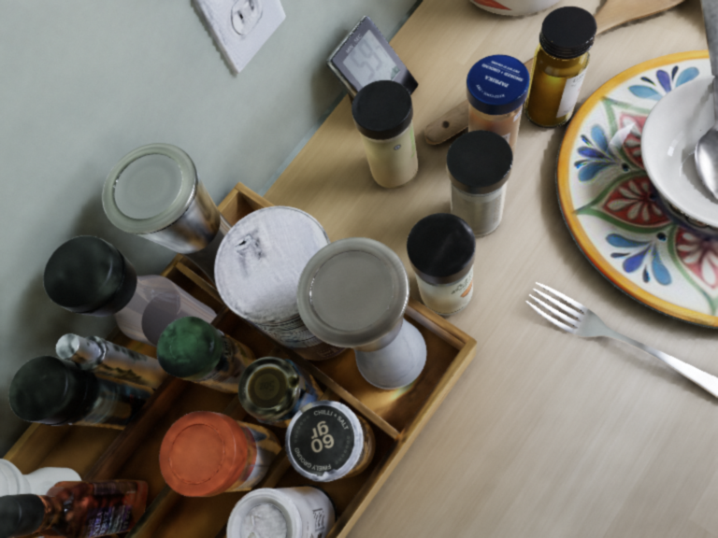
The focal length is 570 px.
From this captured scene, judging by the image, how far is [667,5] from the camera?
1.840 feet

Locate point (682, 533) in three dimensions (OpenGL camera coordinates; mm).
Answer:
(241, -197, -421)

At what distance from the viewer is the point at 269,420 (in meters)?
0.421

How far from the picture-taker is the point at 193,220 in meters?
0.375

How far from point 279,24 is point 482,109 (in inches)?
7.14

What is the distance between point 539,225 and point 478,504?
0.814 feet

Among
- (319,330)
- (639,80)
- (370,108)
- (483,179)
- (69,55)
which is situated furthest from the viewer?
(639,80)

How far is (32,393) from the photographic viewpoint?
39.3 cm

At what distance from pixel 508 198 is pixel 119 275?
1.135 ft

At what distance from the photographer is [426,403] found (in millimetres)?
433

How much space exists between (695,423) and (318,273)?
33.2cm

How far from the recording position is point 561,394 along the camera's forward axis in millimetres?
468

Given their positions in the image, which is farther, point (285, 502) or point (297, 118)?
point (297, 118)

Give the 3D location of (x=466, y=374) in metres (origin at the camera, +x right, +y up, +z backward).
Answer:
(0.092, -0.090, -0.486)

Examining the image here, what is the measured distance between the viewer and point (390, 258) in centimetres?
32.0

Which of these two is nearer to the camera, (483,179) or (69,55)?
(69,55)

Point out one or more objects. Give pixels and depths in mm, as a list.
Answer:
- herb jar [219, 368]: 437 mm

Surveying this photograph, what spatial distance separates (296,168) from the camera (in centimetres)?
58.5
